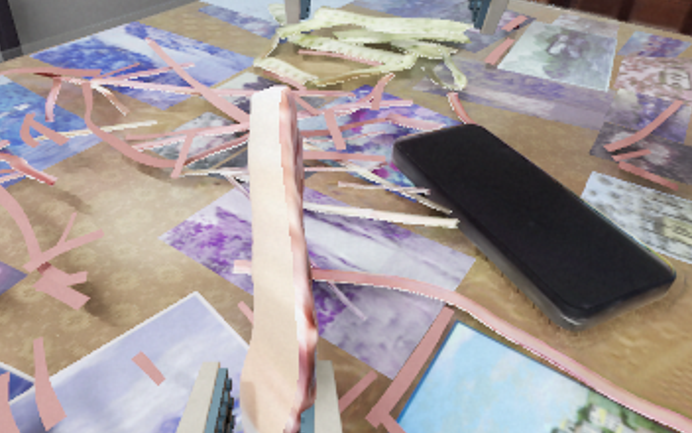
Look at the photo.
The black phone near (551, 264) is how far from the camera? No need to be exact.
30 centimeters.

please estimate depth for the spot at pixel (61, 245)
No need to be exact.
26 centimeters.

Which is closer to where the photo was taken from, the spot at pixel (79, 132) or the spot at pixel (683, 426)?
The spot at pixel (683, 426).

What depth would a depth sensor at the camera report for the spot at pixel (620, 400)? No need to be exact.
25 centimeters.

